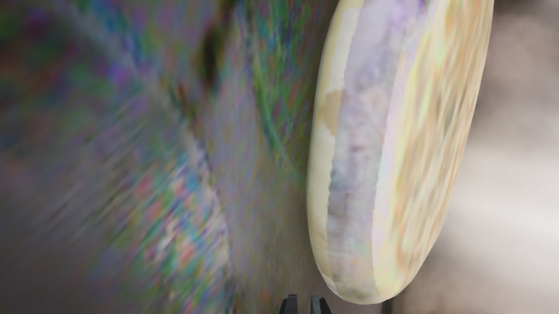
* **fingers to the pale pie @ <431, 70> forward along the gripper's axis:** 0.031 m
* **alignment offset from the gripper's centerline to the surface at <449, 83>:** 0.041 m right, 0.029 m up
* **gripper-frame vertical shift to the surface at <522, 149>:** 0.031 m down
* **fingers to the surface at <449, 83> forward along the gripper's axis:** 0.048 m
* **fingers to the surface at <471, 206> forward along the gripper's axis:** 0.112 m
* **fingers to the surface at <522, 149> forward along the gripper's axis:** 0.120 m
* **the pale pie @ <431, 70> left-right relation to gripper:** right
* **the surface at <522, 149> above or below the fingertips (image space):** above
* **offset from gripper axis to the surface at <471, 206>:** 0.082 m right, 0.056 m down
